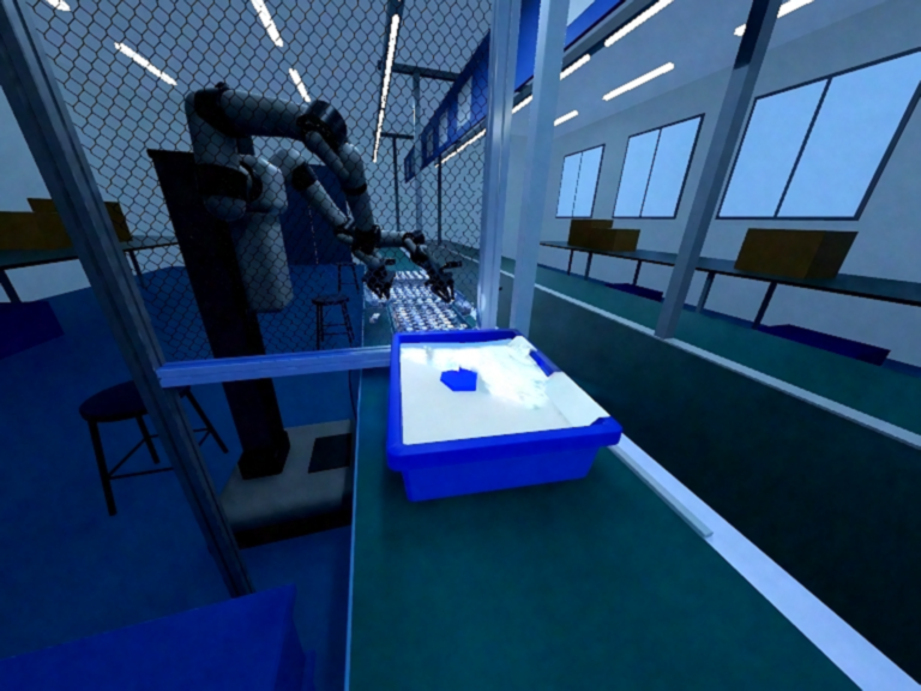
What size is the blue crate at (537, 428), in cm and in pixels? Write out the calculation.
Physical size ≈ 30.9 cm
Edges: (387, 417), (604, 409)
Apparent size = √((604 − 387)² + (417 − 409)²) = 217 px
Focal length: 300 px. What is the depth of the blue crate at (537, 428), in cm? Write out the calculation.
Distance = focal length × physical size / apparent size = 300 × 30.9 / 217 = 42.7 cm
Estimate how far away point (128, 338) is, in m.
0.564
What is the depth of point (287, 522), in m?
1.036
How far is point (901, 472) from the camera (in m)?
0.491
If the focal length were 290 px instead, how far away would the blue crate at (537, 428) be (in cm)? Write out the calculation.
Distance = focal length × physical size / apparent size = 290 × 30.9 / 217 = 41.3 cm
